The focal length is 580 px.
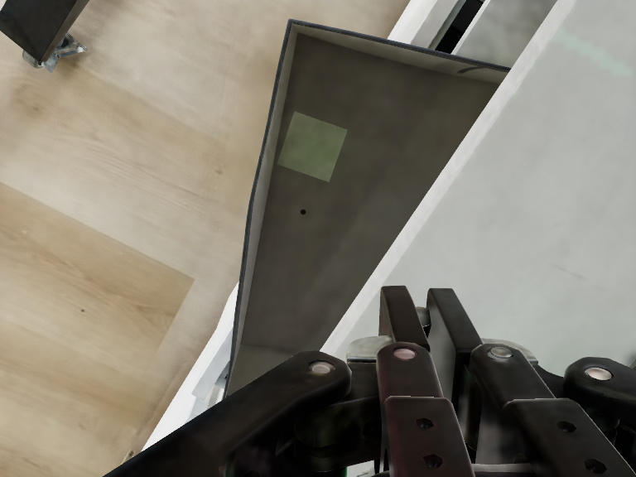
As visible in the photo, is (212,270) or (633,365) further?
(212,270)

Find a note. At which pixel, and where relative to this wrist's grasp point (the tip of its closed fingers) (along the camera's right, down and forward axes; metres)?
(312,139), offset (-0.033, -0.110, 0.340)

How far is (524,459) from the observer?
0.099m

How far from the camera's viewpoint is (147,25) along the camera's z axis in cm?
85.2

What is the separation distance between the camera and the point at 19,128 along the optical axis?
2.944 feet

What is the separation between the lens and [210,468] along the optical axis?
0.288 feet

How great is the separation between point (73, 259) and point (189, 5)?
1.482 feet

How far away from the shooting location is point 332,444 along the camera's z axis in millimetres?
121

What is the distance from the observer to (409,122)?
50.3 cm

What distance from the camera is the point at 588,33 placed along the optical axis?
291mm

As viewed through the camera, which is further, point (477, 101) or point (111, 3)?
point (111, 3)

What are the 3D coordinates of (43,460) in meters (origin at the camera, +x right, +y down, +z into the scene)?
(-0.517, 0.417, 1.088)

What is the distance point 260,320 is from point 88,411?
65.7cm

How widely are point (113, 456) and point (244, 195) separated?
1.873 feet

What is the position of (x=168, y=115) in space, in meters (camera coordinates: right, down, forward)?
(-0.231, -0.190, 0.892)

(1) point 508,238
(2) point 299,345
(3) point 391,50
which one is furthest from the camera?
(2) point 299,345

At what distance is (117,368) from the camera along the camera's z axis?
1.029 metres

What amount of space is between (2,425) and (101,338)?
0.269 metres
